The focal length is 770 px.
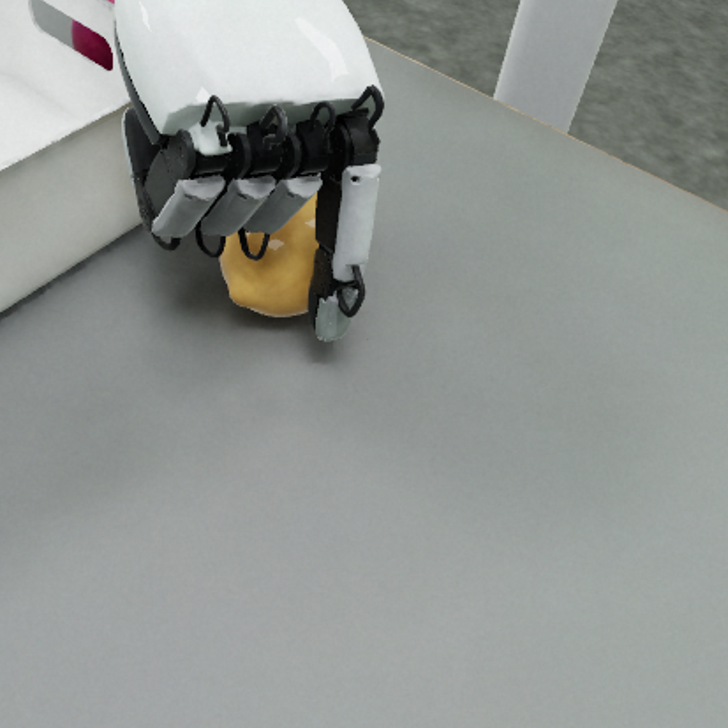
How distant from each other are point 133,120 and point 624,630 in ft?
0.95

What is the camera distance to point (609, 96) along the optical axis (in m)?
2.04

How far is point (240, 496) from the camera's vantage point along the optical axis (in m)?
0.34

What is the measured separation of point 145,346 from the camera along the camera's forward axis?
38.3cm

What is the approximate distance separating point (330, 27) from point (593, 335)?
8.87 inches

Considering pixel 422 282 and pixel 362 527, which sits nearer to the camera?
pixel 362 527

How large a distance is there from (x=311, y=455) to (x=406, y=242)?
0.16 metres

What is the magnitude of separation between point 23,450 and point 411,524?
0.17 metres

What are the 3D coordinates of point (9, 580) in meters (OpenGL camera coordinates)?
(-0.138, -0.084, -0.307)

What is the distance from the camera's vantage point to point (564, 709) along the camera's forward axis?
0.30 meters

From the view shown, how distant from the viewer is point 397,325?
1.345 ft

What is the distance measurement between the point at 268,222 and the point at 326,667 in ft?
0.58

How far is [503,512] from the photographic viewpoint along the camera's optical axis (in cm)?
34.9

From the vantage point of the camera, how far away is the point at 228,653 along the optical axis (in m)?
0.30

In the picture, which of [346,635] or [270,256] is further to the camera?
[270,256]

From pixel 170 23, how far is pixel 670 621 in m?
0.31

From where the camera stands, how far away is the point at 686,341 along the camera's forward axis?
42.8 centimetres

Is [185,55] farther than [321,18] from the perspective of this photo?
No

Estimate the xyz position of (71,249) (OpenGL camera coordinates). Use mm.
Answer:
(-147, 58, -390)

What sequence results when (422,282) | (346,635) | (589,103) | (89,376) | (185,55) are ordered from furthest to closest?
(589,103) → (422,282) → (89,376) → (346,635) → (185,55)

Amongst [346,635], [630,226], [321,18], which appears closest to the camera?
[321,18]

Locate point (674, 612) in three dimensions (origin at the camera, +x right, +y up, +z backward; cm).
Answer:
(13.4, -10.7, -32.9)

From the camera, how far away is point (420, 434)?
369 mm
